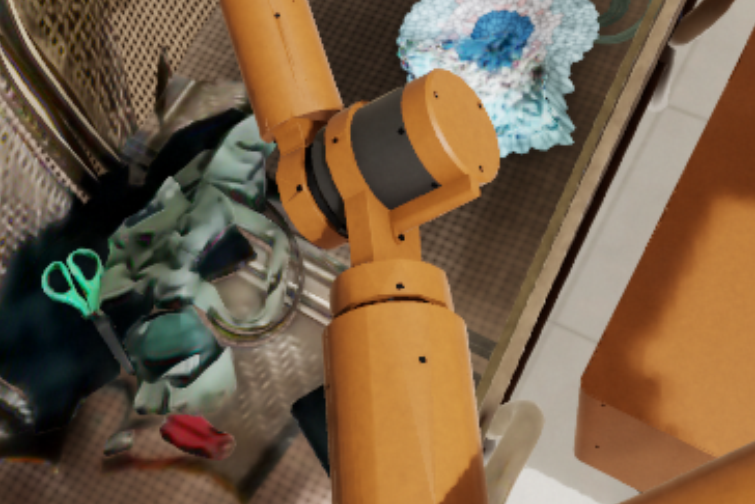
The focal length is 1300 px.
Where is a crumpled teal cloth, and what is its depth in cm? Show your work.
Pixel: (154, 345)
Edge pixels: (173, 311), (187, 414)
Apparent span = sqrt((187 - 173)^2 + (414 - 311)^2) = 104 px
Physical span: about 9.1 cm
Distance from the camera = focal length * physical span / apparent span = 1300 * 9.1 / 104 = 113.8 cm
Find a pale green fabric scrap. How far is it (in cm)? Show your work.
Pixel: (169, 204)
Edge pixels: (132, 240), (182, 191)
Apparent span = sqrt((182 - 132)^2 + (240 - 191)^2) = 70 px
Physical span: about 6.3 cm
Distance from the camera = focal length * physical span / apparent span = 1300 * 6.3 / 70 = 117.0 cm
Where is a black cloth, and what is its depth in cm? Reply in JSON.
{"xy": [48, 353], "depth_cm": 112.3}
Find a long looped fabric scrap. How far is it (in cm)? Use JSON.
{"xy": [252, 225], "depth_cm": 116.6}
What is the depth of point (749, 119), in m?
1.125
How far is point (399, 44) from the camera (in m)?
1.263
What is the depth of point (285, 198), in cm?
70.9
